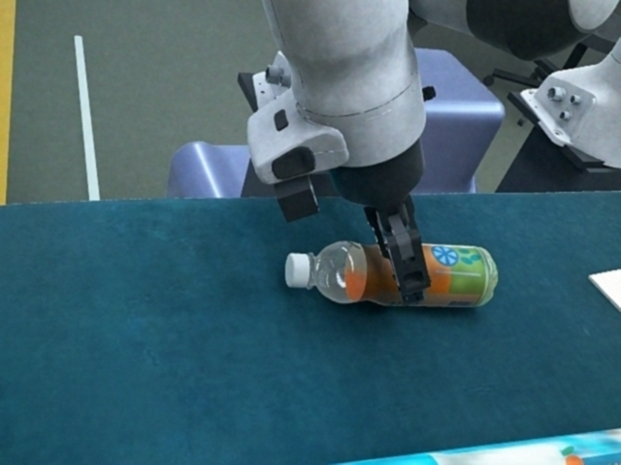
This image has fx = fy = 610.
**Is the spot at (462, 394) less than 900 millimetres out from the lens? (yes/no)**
Yes

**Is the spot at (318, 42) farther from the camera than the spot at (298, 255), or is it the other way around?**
The spot at (298, 255)

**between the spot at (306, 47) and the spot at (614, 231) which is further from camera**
The spot at (614, 231)

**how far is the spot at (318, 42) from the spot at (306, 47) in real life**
10 millimetres

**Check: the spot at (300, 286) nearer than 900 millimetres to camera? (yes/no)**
Yes

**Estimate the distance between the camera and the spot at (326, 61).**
364 millimetres

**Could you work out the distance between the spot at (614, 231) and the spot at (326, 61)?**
621 millimetres

